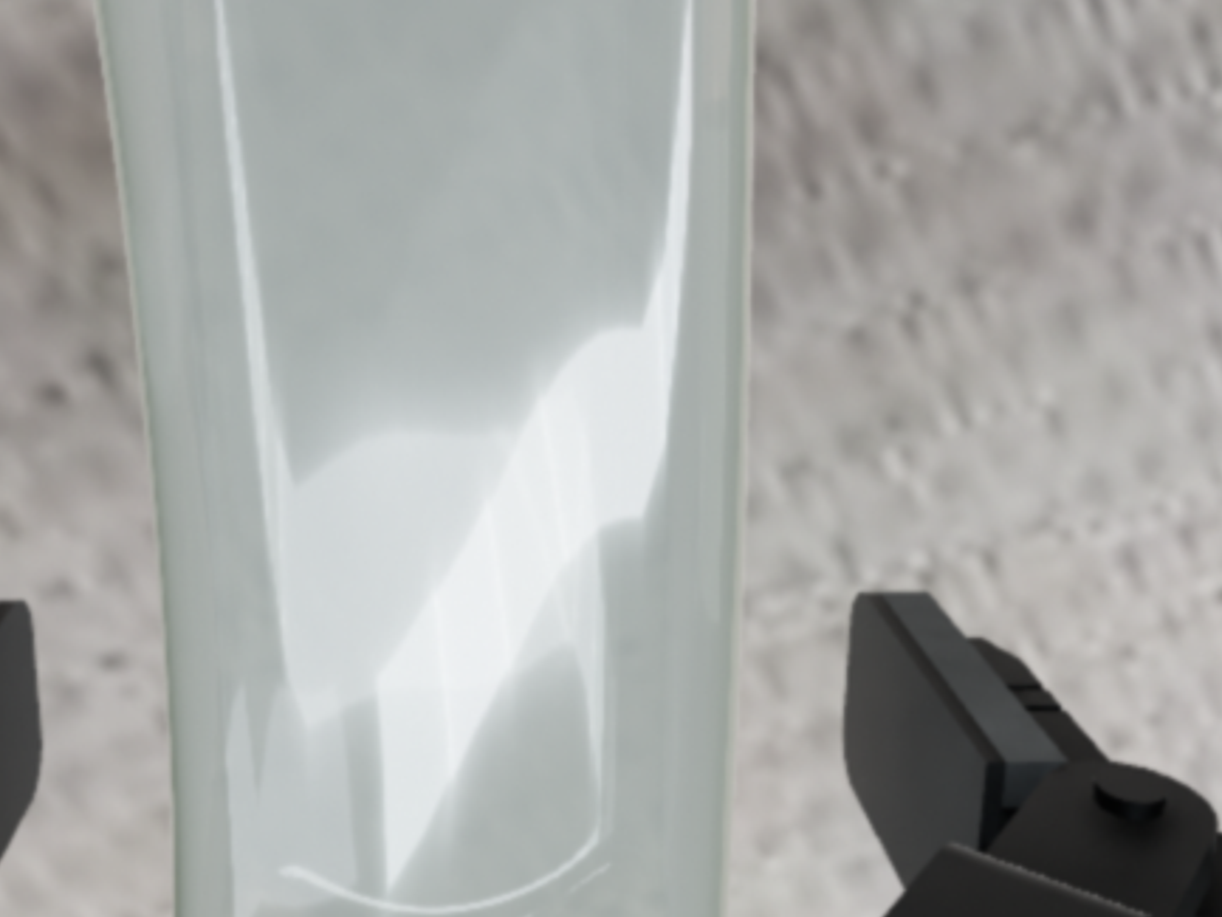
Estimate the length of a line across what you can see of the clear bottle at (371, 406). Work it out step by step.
Physical size ≈ 5.2 cm
Edge pixels: (143, 410), (747, 401)
Size in the image = √((747 − 143)² + (410 − 401)²) = 604 px
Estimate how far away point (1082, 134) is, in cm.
17.4
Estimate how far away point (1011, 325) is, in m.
0.18
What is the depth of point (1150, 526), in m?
0.19
